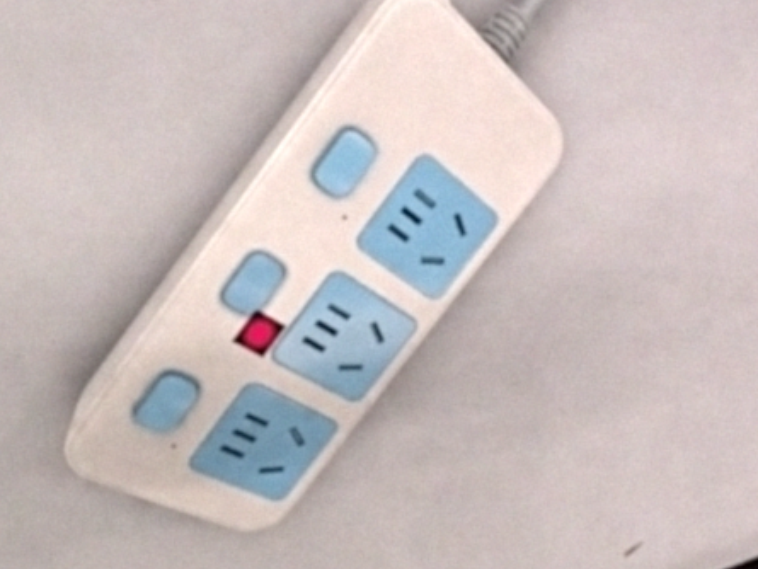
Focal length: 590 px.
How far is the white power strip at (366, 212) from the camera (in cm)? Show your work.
True span ≈ 18.4 cm
Opposite edges: (156, 502), (517, 6)
Span in pixels = sqrt((517 - 156)^2 + (502 - 6)^2) = 613 px
Distance = focal length * true span / span in pixels = 590 * 18.4 / 613 = 17.7 cm
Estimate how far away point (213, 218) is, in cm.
17.2
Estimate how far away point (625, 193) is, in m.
0.24
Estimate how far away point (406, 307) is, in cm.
18.6
